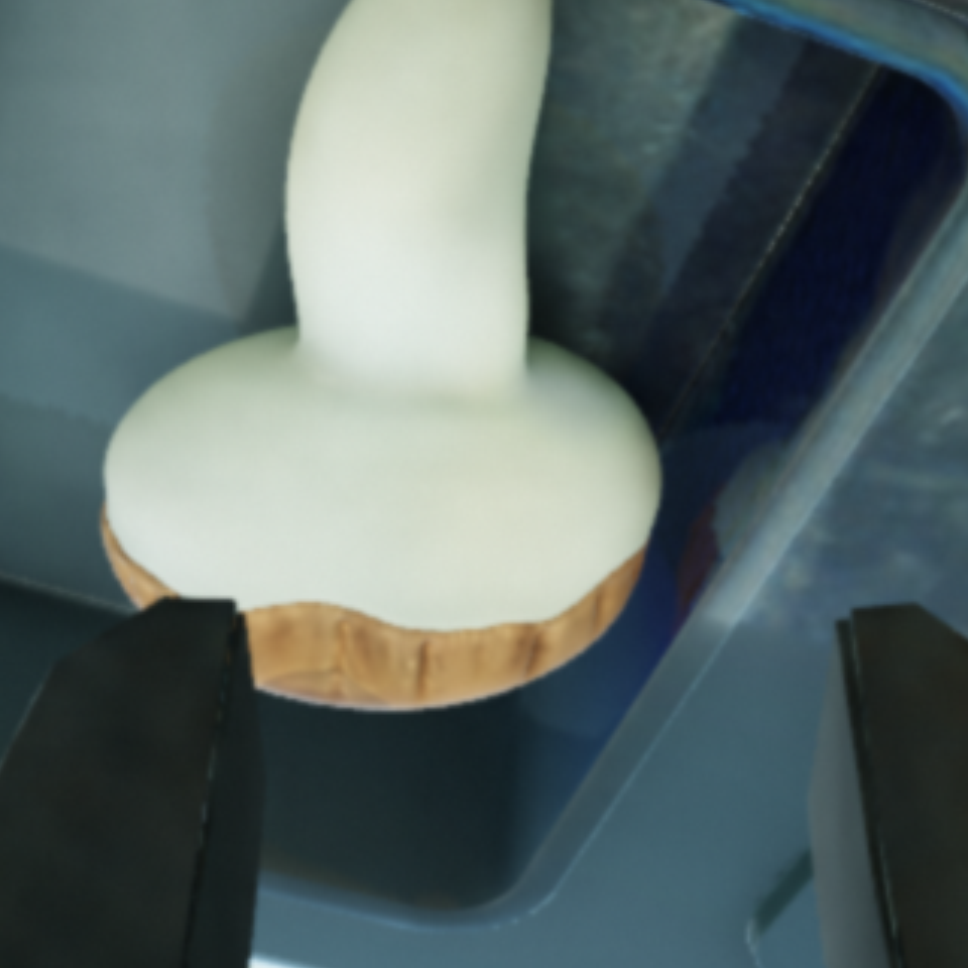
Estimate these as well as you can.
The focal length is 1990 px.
**Question:** Give the horizontal offset in the image from the fingertips to the mushroom toy at (497, 524).
**Answer:** The off-center distance of the mushroom toy at (497, 524) from the gripper centerline is 5 mm left.

**Question:** Give the horizontal offset in the image from the fingertips to pixel (576, 893).
**Answer:** The off-center distance of pixel (576, 893) from the gripper centerline is 3 mm right.

**Question:** Give the horizontal offset in the image from the fingertips to pixel (46, 137).
**Answer:** The off-center distance of pixel (46, 137) from the gripper centerline is 52 mm left.

**Question:** What distance along the pointing axis separates the jaws from the mushroom toy at (497, 524)?
**Answer:** Measured along the approach axis, the fingertips are short of the mushroom toy at (497, 524) by 44 mm.

**Question:** How far does the hand have to reach forward to get level with pixel (576, 893)?
**Answer:** The remaining forward travel before the fingers are even with pixel (576, 893) is 48 mm.

